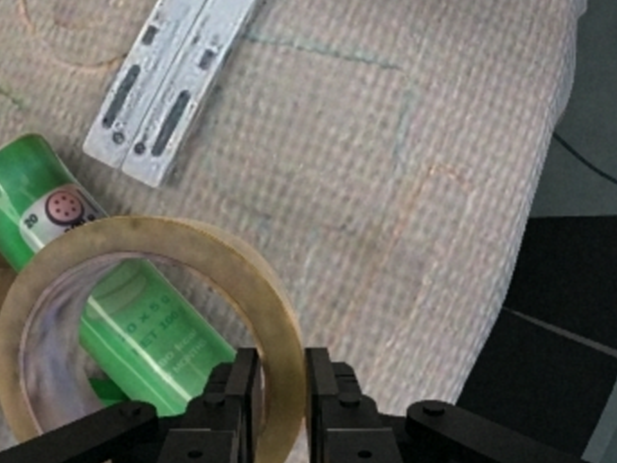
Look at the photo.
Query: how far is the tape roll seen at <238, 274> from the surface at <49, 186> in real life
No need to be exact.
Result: approximately 0.19 meters
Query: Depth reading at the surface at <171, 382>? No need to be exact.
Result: approximately 0.27 meters
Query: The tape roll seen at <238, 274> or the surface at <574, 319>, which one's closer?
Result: the tape roll seen at <238, 274>
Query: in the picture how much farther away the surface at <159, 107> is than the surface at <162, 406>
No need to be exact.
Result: approximately 0.05 meters
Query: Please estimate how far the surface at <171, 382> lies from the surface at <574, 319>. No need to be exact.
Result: approximately 0.44 meters
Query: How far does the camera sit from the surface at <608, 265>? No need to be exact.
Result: approximately 0.48 meters
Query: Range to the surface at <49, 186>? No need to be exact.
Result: approximately 0.27 meters
